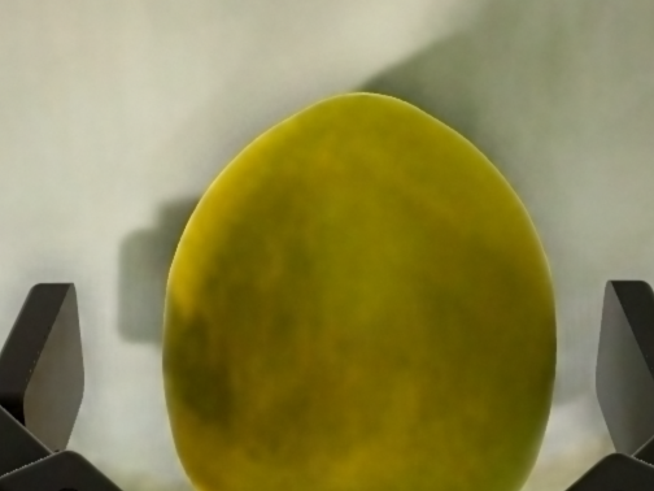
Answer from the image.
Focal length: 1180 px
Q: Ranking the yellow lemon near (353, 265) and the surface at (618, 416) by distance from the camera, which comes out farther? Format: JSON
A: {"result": "surface at (618, 416)"}
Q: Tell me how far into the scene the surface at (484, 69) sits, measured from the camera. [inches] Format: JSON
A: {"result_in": 8.2}
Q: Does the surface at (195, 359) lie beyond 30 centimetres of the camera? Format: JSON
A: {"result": false}
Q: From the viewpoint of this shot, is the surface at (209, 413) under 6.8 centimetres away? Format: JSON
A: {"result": false}
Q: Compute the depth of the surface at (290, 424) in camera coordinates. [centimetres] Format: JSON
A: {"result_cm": 16.0}
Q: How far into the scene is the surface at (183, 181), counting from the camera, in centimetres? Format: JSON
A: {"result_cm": 20.7}
